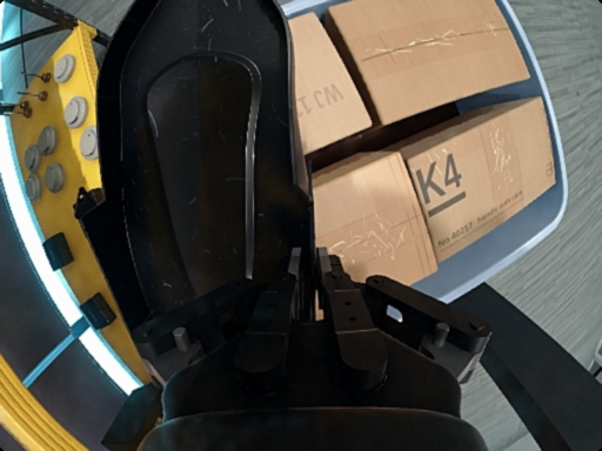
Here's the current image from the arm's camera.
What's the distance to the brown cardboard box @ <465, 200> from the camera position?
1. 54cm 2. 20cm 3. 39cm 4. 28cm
4.

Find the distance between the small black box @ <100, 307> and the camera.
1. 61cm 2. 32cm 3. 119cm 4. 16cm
1.

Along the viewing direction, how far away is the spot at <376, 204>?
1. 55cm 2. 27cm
2.

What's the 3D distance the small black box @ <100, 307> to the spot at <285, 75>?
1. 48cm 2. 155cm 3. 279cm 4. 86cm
4.

